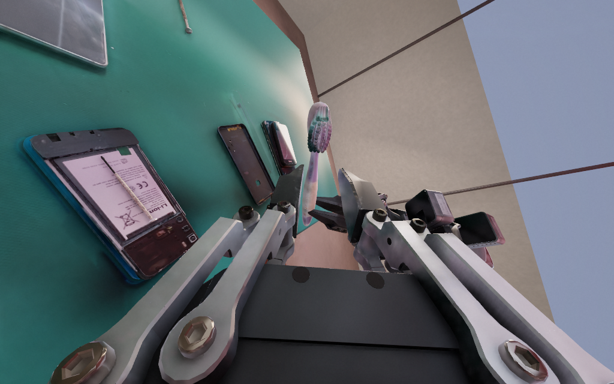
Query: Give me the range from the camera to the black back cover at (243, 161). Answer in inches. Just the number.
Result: 15.1
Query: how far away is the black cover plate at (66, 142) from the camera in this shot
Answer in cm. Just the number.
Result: 17.3
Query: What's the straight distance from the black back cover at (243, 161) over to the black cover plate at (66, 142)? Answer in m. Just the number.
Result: 0.230
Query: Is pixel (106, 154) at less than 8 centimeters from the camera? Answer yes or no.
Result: No
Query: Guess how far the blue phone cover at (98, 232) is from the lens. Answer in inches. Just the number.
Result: 7.3
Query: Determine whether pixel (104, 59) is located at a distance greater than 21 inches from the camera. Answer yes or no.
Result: No
